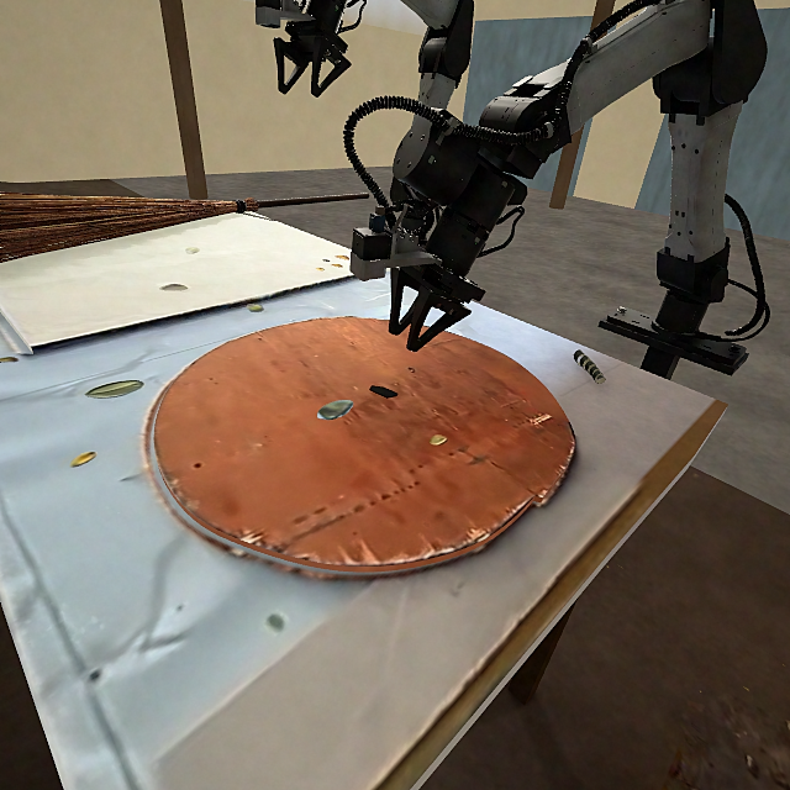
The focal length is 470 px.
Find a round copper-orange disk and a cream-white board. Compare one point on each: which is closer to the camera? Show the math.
Round copper-orange disk: at (343, 474), depth ≈ 45.7 cm
Cream-white board: at (240, 246), depth ≈ 104.9 cm
Depths: 45.7 < 104.9
Answer: round copper-orange disk
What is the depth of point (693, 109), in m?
0.56
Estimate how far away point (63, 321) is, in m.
0.68
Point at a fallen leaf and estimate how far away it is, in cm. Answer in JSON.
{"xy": [117, 390], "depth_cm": 56.1}
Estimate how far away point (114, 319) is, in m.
0.70
